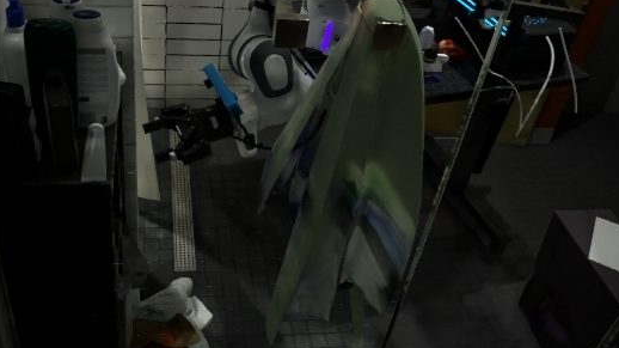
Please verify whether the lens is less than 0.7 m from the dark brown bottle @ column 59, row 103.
no
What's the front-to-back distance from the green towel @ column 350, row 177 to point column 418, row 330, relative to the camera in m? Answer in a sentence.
I'd say 0.81 m.
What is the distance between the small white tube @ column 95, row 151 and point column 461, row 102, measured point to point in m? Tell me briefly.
Roughly 2.09 m.
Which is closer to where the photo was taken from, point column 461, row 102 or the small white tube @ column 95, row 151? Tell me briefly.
The small white tube @ column 95, row 151, I think.
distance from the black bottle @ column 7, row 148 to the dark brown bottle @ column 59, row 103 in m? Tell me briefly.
Looks like 0.12 m.
